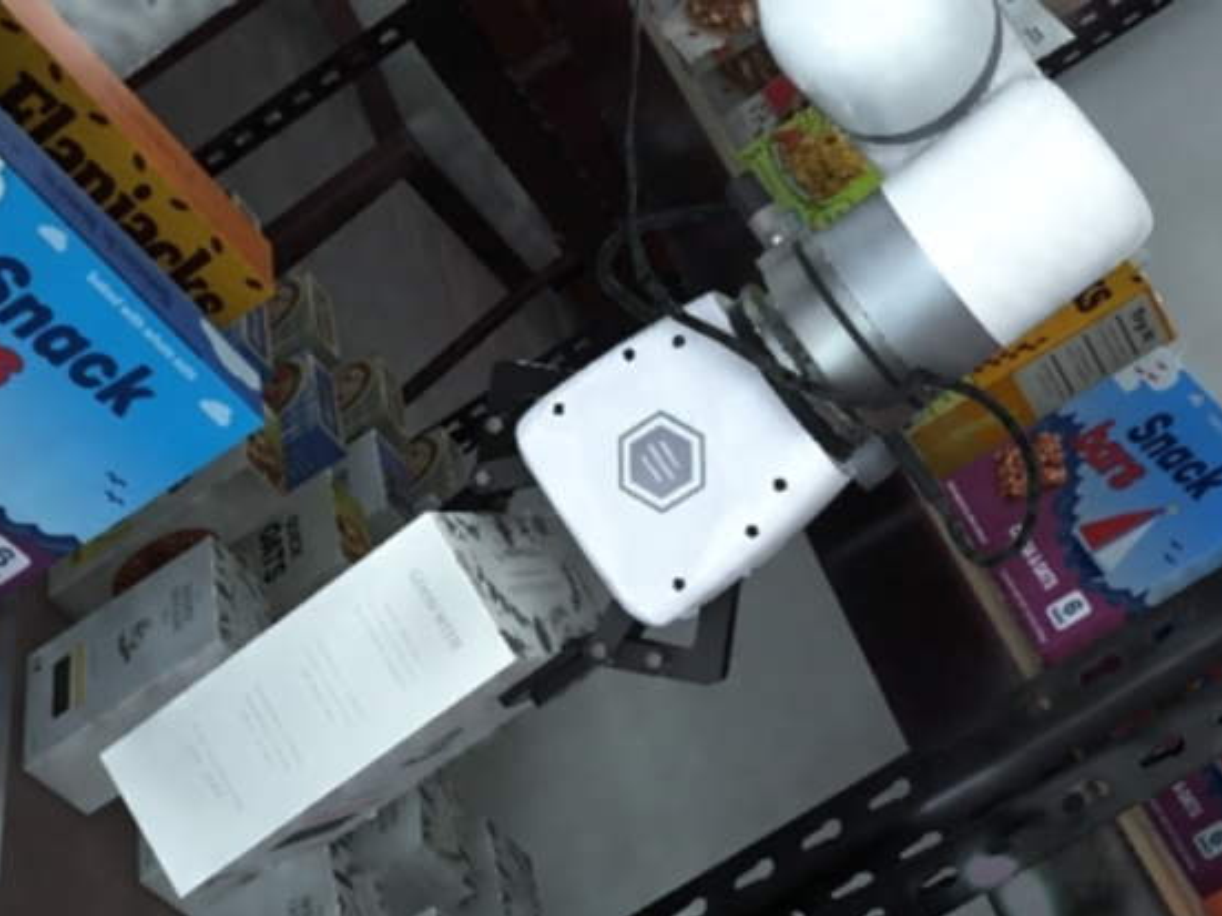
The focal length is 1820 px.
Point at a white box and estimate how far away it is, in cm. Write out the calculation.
Position in the image: (347, 750)
Edge pixels: (146, 838), (563, 549)
Size in pixels = sqrt((563 - 146)**2 + (838 - 549)**2) = 507 px
Physical size ~ 20.3 cm
Depth = focal length * physical size / size in pixels = 1820 * 20.3 / 507 = 72.9 cm
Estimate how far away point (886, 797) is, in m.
1.47
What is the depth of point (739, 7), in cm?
144.9
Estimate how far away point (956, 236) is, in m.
0.64
